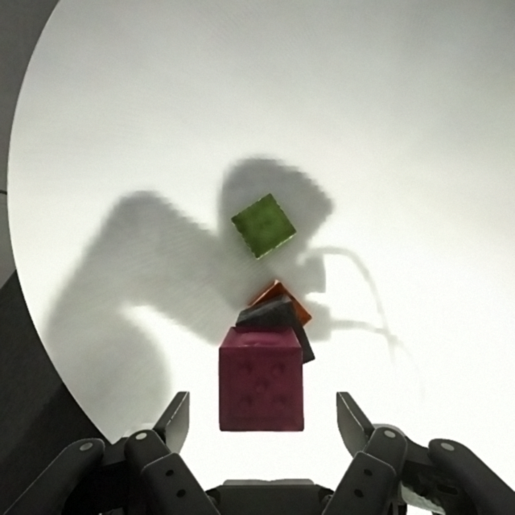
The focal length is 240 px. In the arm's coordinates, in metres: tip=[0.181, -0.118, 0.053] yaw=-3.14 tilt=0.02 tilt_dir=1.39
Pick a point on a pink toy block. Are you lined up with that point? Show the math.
Pink toy block: at (253, 404)
Going straight down, the gripper lands at: (262, 393)
Offset right in the image ≈ -0.005 m
Offset up in the image ≈ -0.007 m
Image right, in the arm's axes = (cos(yaw), sin(yaw)) = (cos(-3.14), sin(-3.14)) = (-1.000, -0.002)
Image up, in the arm's axes = (-sin(yaw), cos(yaw)) = (0.002, -1.000)
Move = offset right × image right + offset up × image up = -0.005 × (-1.000, -0.002) + (-0.007) × (0.002, -1.000) = (0.005, 0.007) m
New position = tip + move = (0.181, -0.118) + (0.005, 0.007) = (0.186, -0.111) m
Length of the move = √(0.005² + 0.007²) = 0.009 m
Lined up (within 0.02 m)? 0.009 < 0.02, so yes
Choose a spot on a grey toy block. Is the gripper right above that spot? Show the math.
Grey toy block: at (273, 313)
Going straight down, the gripper lands at: (262, 393)
Offset right in the image ≈ 0.011 m
Offset up in the image ≈ 0.043 m
Image right, in the arm's axes = (cos(yaw), sin(yaw)) = (cos(-3.14), sin(-3.14)) = (-1.000, -0.002)
Image up, in the arm's axes = (-sin(yaw), cos(yaw)) = (0.002, -1.000)
Move = offset right × image right + offset up × image up = 0.011 × (-1.000, -0.002) + 0.043 × (0.002, -1.000) = (-0.011, -0.043) m
New position = tip + move = (0.181, -0.118) + (-0.011, -0.043) = (0.170, -0.161) m
Length of the move = √((-0.011)² + (-0.043)²) = 0.044 m
Lined up (within 0.02 m)? 0.044 ≥ 0.02, so no
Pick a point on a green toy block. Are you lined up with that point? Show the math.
Green toy block: at (268, 225)
Going straight down, the gripper lands at: (262, 393)
Offset right in the image ≈ 0.009 m
Offset up in the image ≈ 0.129 m
Image right, in the arm's axes = (cos(yaw), sin(yaw)) = (cos(-3.14), sin(-3.14)) = (-1.000, -0.002)
Image up, in the arm's axes = (-sin(yaw), cos(yaw)) = (0.002, -1.000)
Move = offset right × image right + offset up × image up = 0.009 × (-1.000, -0.002) + 0.129 × (0.002, -1.000) = (-0.009, -0.129) m
New position = tip + move = (0.181, -0.118) + (-0.009, -0.129) = (0.172, -0.247) m
Length of the move = √((-0.009)² + (-0.129)²) = 0.129 m
Lined up (within 0.02 m)? 0.129 ≥ 0.02, so no
